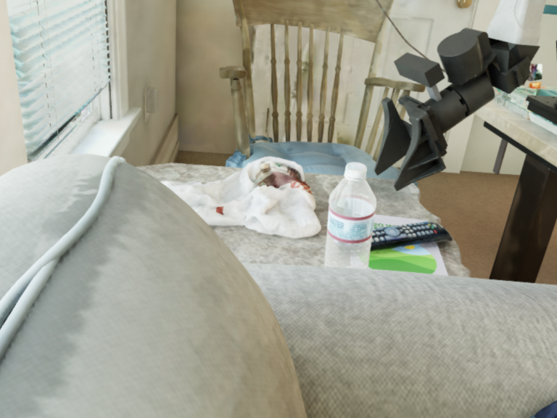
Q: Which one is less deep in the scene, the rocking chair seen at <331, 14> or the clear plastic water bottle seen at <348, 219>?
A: the clear plastic water bottle
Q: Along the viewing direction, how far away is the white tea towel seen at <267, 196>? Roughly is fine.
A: about 0.96 meters
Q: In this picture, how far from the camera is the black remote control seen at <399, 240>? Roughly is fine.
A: about 0.90 meters
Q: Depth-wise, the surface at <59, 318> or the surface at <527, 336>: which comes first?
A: the surface at <59, 318>
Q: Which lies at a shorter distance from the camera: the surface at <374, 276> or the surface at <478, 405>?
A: the surface at <478, 405>
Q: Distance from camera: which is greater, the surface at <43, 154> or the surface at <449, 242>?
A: the surface at <43, 154>
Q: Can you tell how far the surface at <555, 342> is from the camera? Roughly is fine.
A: about 0.51 meters
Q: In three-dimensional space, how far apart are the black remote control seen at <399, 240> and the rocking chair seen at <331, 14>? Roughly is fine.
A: about 1.05 meters
